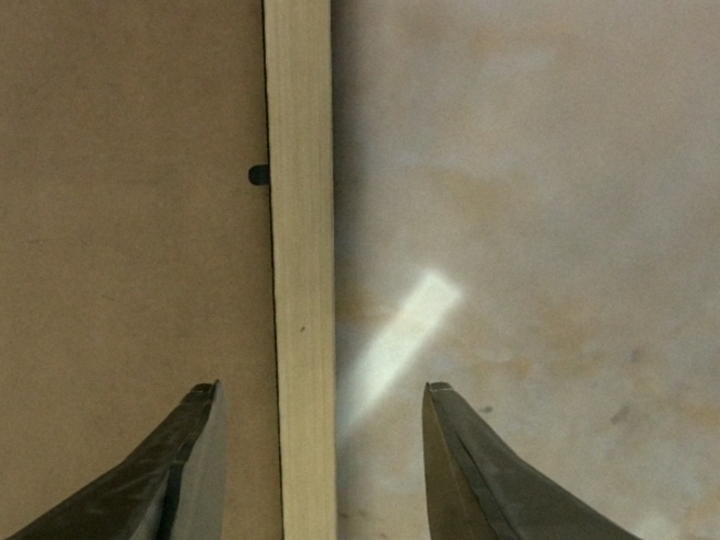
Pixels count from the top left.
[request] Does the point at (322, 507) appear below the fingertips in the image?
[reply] Yes.
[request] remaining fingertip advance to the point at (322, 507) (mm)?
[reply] 18 millimeters.
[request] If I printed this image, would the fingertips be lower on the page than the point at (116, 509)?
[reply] No.
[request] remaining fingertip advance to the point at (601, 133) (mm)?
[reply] 95 millimeters.
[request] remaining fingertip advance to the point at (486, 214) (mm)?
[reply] 81 millimeters.
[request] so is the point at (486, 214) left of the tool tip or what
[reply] No.
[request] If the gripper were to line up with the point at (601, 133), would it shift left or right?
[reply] Right.
